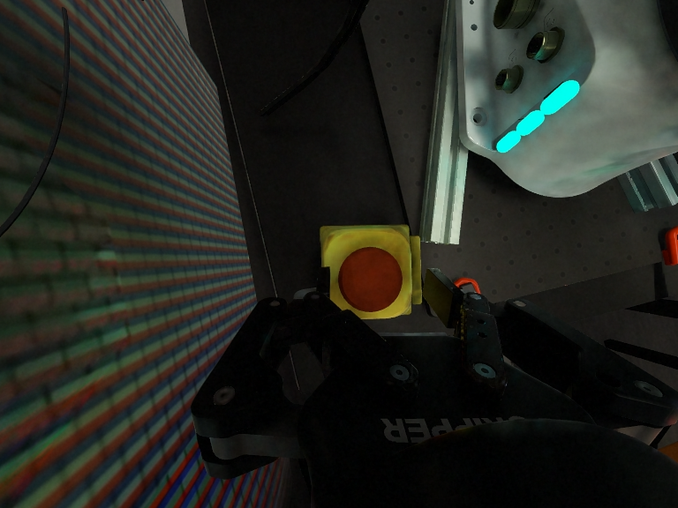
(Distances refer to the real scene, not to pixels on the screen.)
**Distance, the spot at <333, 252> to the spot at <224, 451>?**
13.5 centimeters

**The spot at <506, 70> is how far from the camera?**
18.0 centimeters

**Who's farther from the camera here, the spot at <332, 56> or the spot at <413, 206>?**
The spot at <413, 206>

